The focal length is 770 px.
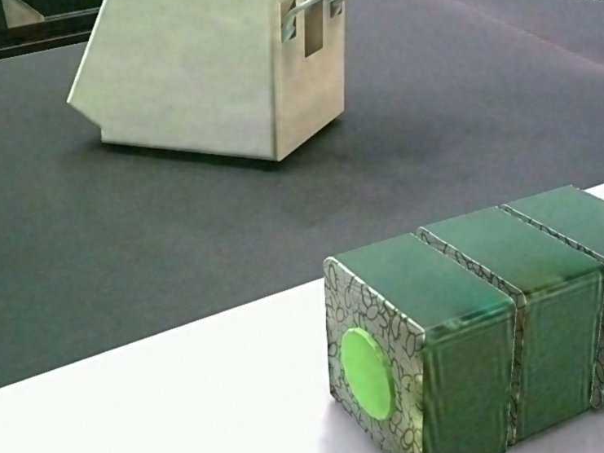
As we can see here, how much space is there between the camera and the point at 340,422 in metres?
0.169

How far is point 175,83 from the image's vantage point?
0.324 m

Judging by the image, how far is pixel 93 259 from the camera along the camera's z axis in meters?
0.262

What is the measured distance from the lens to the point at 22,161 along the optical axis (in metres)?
0.353

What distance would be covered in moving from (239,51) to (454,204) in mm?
104

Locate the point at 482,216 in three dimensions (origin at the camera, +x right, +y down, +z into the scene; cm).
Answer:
(4.1, -0.2, 17.3)

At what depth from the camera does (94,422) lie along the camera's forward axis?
17.5 cm

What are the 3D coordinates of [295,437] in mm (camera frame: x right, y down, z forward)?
(-1, 45, 166)

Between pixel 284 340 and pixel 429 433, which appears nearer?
pixel 429 433

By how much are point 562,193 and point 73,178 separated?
21.8 cm

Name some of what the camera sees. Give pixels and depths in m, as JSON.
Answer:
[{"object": "dark green block", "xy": [405, 306], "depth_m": 0.140}]

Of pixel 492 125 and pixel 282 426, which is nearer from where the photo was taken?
pixel 282 426

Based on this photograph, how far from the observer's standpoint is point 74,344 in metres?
0.217

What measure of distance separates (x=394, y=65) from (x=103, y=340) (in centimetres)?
30.2

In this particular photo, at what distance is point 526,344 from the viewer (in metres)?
0.147

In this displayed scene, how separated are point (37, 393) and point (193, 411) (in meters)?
0.040

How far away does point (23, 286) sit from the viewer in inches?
9.79

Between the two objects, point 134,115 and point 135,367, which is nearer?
point 135,367
